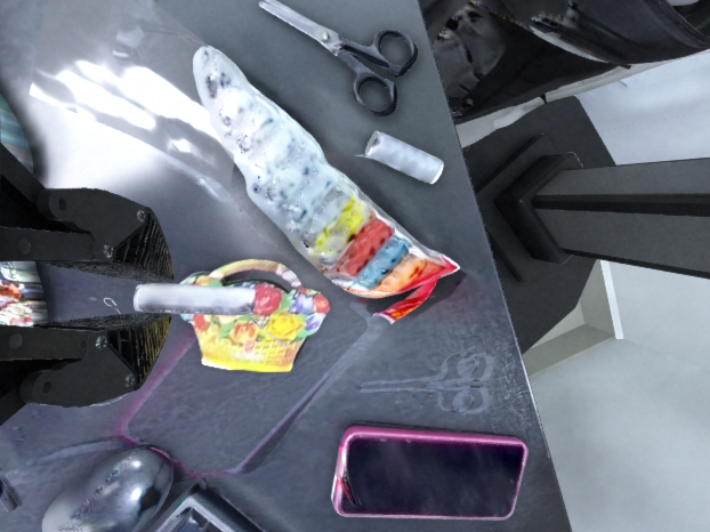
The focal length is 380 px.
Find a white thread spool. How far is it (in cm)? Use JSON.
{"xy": [143, 296], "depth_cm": 18.5}
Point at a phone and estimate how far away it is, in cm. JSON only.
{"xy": [429, 490], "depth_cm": 34.0}
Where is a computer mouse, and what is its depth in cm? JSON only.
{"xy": [129, 500], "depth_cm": 28.0}
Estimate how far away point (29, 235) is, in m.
0.095
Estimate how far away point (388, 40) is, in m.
0.272
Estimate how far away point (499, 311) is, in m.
0.330
